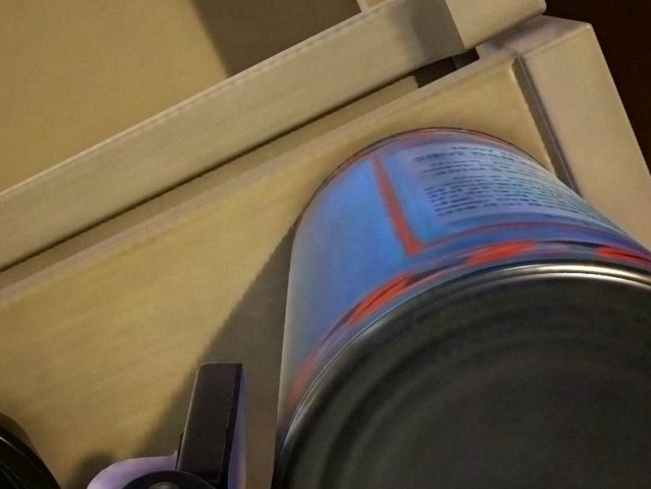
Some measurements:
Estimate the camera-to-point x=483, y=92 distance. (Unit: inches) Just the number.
8.9
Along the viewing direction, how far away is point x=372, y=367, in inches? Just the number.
4.8
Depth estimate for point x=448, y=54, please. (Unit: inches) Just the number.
10.0
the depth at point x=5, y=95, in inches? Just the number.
16.0
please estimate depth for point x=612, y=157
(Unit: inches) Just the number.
8.9
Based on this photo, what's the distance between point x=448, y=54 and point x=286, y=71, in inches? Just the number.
1.8
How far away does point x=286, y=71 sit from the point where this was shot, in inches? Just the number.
10.4
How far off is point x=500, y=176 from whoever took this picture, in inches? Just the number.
6.7
